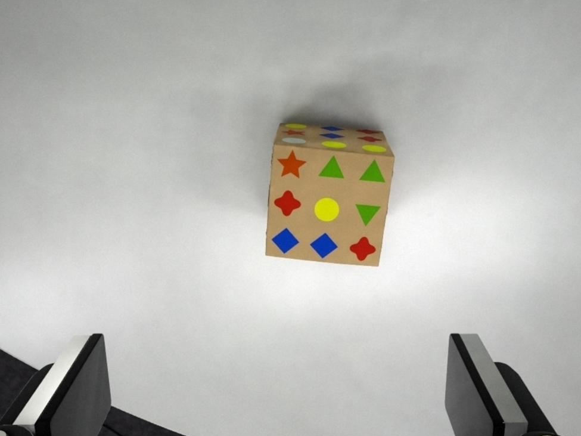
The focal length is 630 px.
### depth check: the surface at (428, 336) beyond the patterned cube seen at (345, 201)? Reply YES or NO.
YES.

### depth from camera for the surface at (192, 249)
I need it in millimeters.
349 millimeters from the camera.

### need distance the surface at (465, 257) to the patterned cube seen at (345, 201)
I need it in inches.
About 3.9 inches apart.

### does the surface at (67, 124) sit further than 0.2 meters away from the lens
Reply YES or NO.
YES.

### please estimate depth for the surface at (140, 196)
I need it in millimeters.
Roughly 341 millimeters.

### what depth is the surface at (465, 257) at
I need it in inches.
Its depth is about 13.5 inches.

